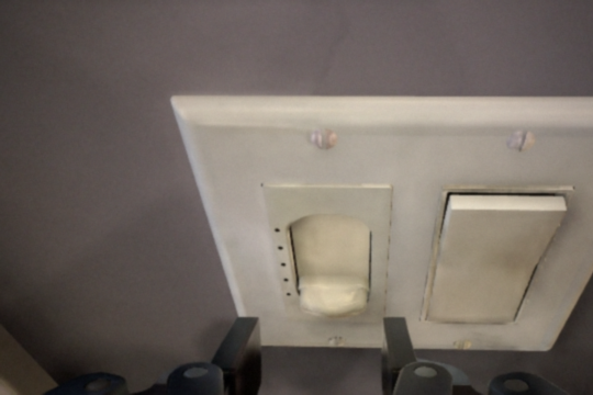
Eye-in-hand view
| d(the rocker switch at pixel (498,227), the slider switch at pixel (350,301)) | 0.052 m. |
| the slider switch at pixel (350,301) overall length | 0.021 m. |
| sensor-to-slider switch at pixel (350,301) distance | 0.166 m. |
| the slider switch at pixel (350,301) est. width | 0.013 m. |
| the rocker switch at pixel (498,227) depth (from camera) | 0.141 m. |
